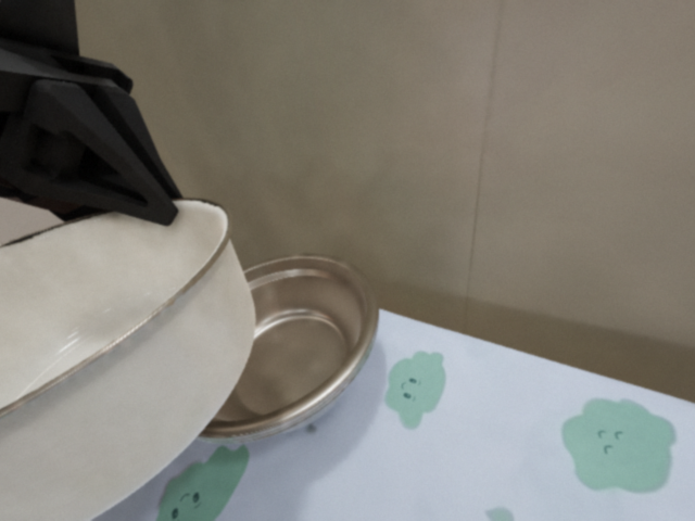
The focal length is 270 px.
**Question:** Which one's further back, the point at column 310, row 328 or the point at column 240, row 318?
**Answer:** the point at column 310, row 328

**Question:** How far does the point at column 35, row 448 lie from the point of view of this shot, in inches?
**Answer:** 2.6 inches

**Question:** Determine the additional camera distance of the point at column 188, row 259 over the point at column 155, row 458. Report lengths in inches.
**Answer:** 3.9 inches

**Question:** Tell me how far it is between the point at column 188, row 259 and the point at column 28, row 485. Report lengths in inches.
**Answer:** 5.5 inches

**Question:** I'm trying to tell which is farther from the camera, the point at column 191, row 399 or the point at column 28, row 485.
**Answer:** the point at column 191, row 399

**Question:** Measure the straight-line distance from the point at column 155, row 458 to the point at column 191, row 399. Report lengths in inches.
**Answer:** 0.8 inches

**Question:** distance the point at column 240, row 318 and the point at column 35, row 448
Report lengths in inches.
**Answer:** 2.7 inches

